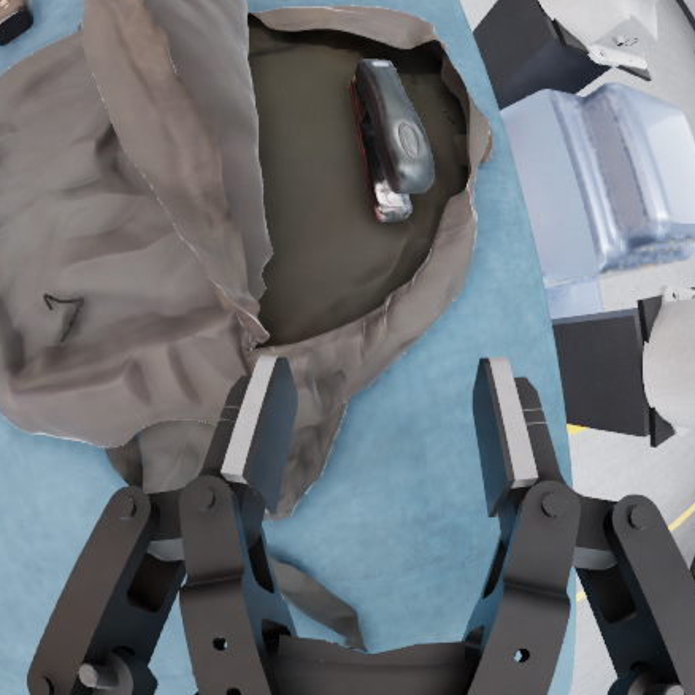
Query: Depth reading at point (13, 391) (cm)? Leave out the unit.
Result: 18.8
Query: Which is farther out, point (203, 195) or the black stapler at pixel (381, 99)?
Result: black stapler at pixel (381, 99)
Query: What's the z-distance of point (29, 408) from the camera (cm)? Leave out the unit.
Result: 19.3
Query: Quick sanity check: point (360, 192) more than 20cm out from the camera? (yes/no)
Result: yes
